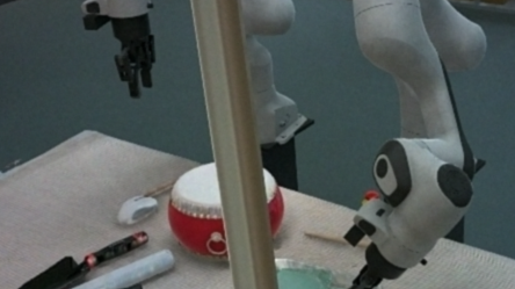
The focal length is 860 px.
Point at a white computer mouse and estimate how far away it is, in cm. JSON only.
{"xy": [131, 214], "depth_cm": 187.3}
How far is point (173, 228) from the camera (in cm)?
172.9
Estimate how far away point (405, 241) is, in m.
1.354
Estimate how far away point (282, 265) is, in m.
1.687
